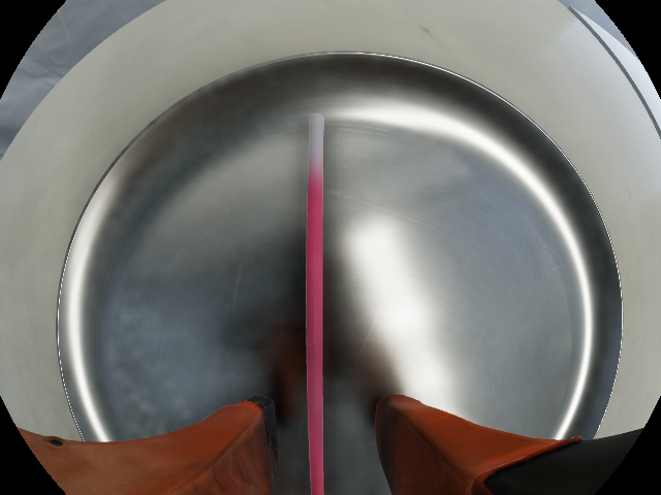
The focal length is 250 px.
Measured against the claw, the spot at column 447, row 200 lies right.
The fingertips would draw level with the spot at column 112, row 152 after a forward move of 12 millimetres.
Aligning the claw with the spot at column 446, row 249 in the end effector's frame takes 38 millimetres to the right and 51 millimetres up.
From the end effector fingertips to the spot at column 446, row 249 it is 65 millimetres.
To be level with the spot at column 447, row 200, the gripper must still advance 8 millimetres.
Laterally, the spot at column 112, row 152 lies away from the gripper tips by 109 millimetres to the left.
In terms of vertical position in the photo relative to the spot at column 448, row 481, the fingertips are further up.
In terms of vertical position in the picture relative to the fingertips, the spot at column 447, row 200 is further up.
